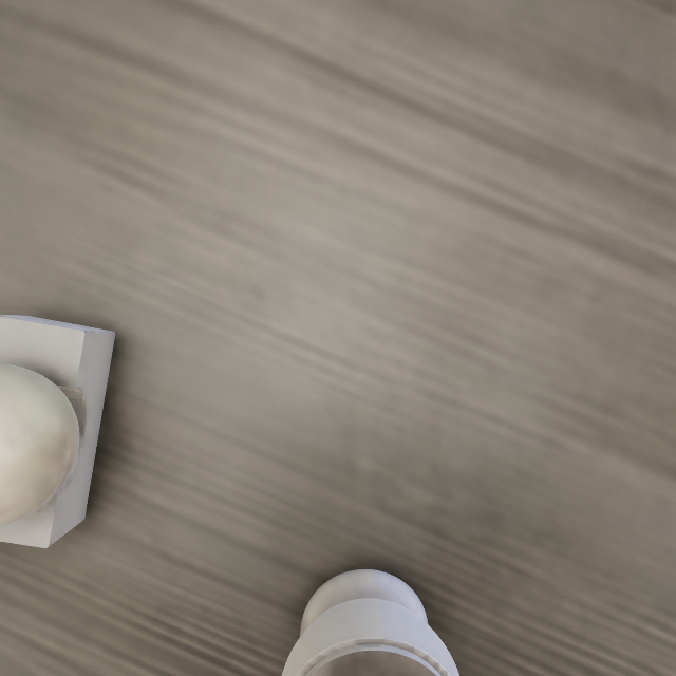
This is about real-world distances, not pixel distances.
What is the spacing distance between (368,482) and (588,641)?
88 mm

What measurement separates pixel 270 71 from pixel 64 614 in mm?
186

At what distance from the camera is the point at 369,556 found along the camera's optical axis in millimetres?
226

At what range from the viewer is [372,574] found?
0.22 m

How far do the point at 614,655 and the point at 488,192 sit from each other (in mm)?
154

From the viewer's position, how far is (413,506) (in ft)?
0.74

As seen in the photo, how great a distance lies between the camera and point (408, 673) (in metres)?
0.19

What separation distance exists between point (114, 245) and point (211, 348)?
4.5 centimetres

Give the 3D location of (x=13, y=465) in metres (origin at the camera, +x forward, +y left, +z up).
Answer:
(0.163, 0.075, -0.029)

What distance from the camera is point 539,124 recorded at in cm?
22.5

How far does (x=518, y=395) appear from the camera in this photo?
0.23 metres

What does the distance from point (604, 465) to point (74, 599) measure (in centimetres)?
17.6

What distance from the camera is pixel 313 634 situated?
0.18 metres

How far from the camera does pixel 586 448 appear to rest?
0.23 metres

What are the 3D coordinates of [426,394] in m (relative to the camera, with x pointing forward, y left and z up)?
(0.226, -0.028, -0.018)

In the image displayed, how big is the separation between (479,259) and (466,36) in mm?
71

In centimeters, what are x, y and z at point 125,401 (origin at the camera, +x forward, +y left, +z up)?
(22.6, 6.8, -2.1)

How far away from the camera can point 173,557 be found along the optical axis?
22.6cm
